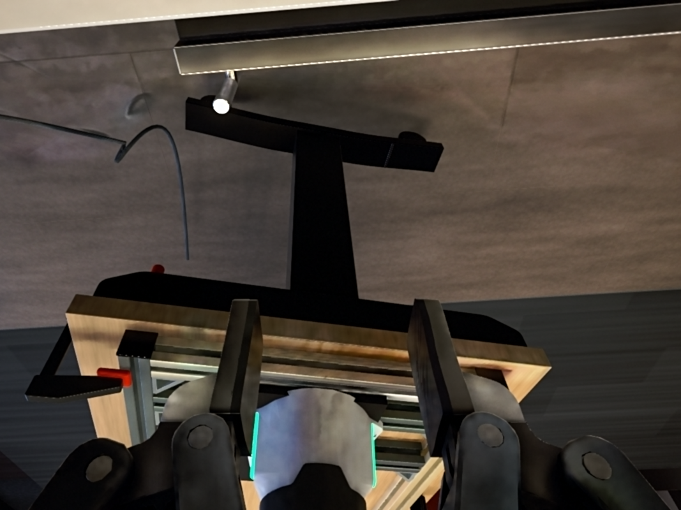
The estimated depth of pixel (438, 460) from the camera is 2 feet.
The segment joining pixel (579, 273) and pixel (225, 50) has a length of 5 feet.
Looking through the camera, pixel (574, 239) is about 5 feet away.
